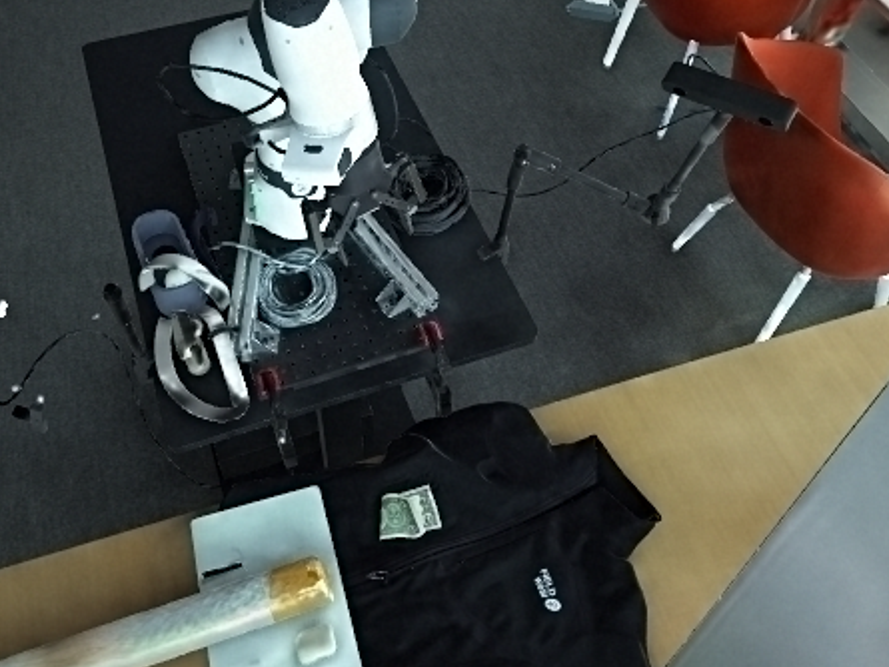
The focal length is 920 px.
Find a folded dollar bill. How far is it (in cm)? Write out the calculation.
Position in the image: (408, 506)
Opposite edges: (381, 520), (437, 507)
Span in pixels = sqrt((437 - 381)^2 + (520 - 507)^2) = 57 px
True span: about 8.6 cm
Distance from the camera = focal length * true span / span in pixels = 920 * 8.6 / 57 = 138.8 cm
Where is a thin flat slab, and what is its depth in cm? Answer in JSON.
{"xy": [262, 662], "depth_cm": 125.5}
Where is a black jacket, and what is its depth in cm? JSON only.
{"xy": [578, 658], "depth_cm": 126.2}
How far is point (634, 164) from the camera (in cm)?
287.8
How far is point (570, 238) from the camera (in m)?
2.684
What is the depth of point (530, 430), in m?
1.462
